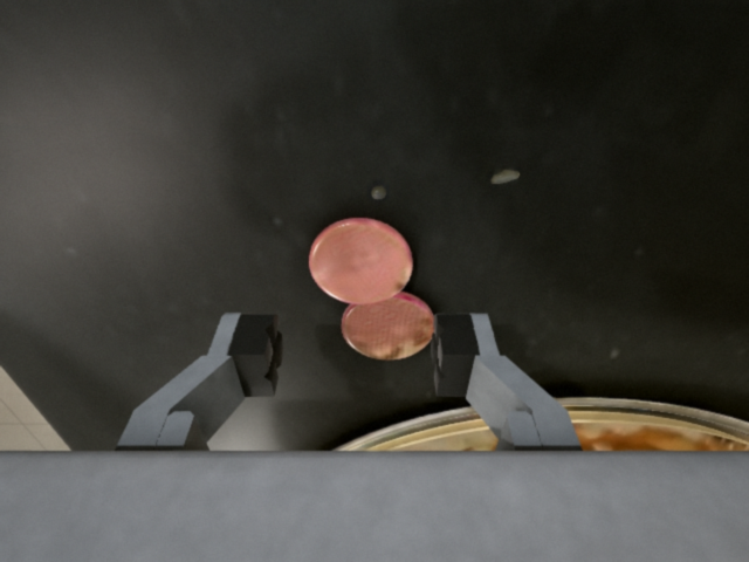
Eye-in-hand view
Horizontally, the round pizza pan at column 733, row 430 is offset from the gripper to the right.
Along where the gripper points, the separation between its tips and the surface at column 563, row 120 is one inch.
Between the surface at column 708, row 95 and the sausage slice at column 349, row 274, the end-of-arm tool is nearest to the sausage slice at column 349, row 274.
